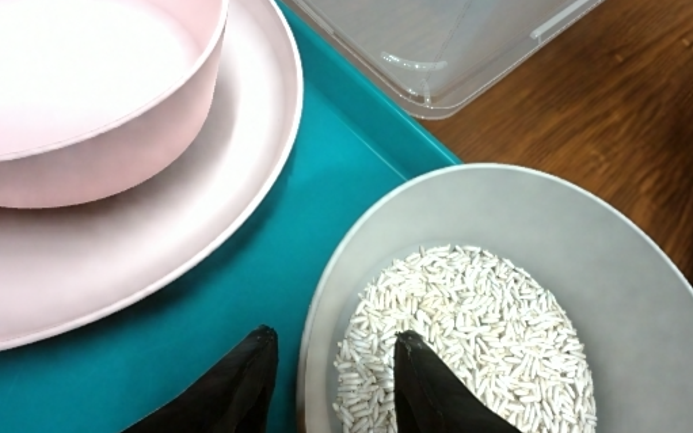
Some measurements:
[INFO] Distance (the surface at (365, 129), the grey bowl seen at (674, 375)): 0.138 m.
[INFO] Distance (the surface at (208, 231), the rice seen at (478, 360)): 0.101 m.
[INFO] Distance (the surface at (205, 186), the surface at (532, 391)): 0.132 m.
[INFO] Distance (the surface at (357, 387), the surface at (126, 365)): 0.070 m.
[INFO] lens-to-rice seen at (478, 360) distance: 0.119 m.
[INFO] the grey bowl seen at (674, 375) depth estimate: 0.108 m.
